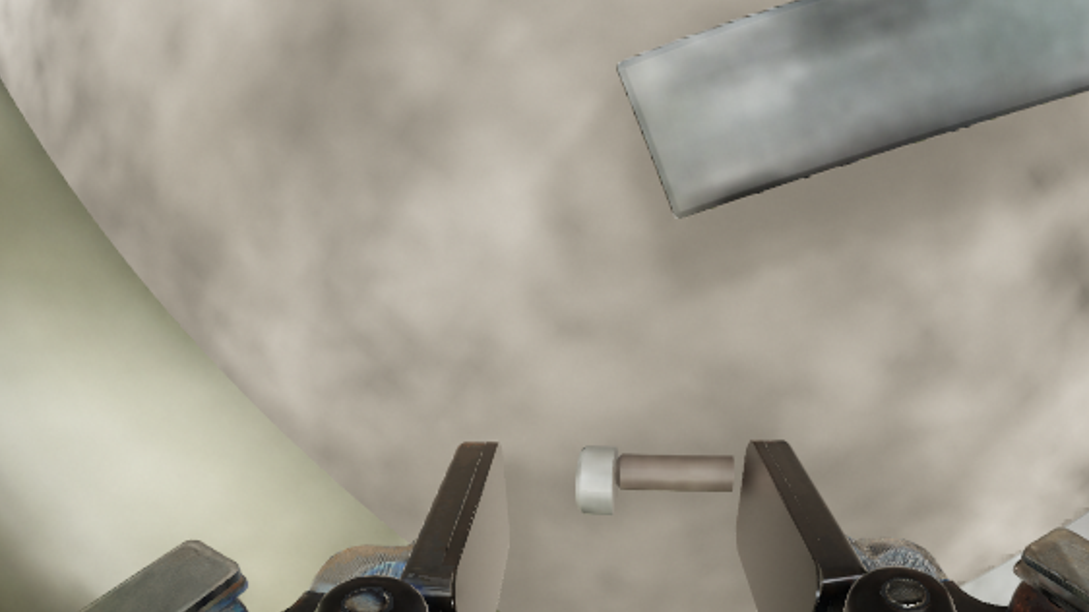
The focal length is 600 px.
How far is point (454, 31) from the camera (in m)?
0.082
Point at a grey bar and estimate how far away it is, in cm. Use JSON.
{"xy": [962, 72], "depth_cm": 5.8}
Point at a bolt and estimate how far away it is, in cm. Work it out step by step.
Location: (603, 477)
Edge pixels: (575, 480), (733, 480)
Size in the image = 733 − 575 = 158 px
True size ≈ 2.6 cm
Distance = focal length × true size / size in the image = 600 × 2.6 / 158 = 9.9 cm
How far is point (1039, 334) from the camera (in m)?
0.086
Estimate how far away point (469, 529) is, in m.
0.068
